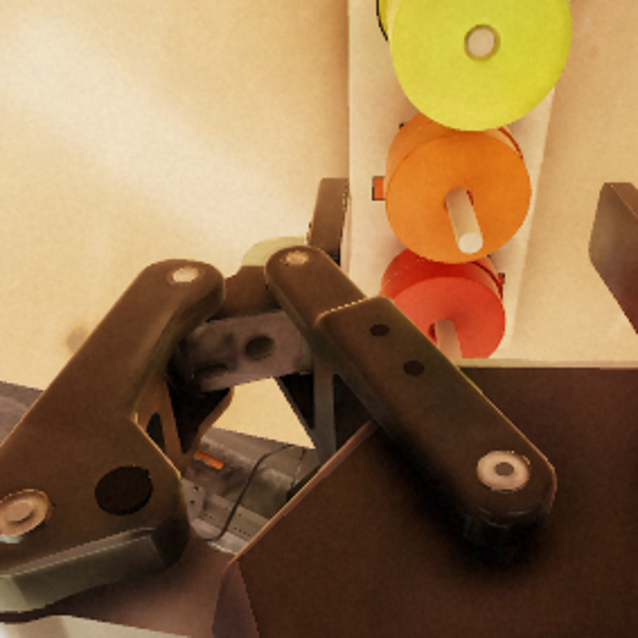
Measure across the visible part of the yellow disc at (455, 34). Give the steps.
Real size ≈ 3.7 cm
Opposite edges: (390, 34), (572, 34)
Size in the image = 572 - 390 = 182 px
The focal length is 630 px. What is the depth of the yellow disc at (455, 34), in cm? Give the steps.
Distance = focal length * real size / size in the image = 630 * 3.7 / 182 = 12.8 cm
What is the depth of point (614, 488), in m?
0.072
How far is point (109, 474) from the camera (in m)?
0.067
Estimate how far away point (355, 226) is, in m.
0.184
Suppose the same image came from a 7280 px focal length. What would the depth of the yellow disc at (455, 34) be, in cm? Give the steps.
Distance = focal length * real size / size in the image = 7280 * 3.7 / 182 = 148.0 cm
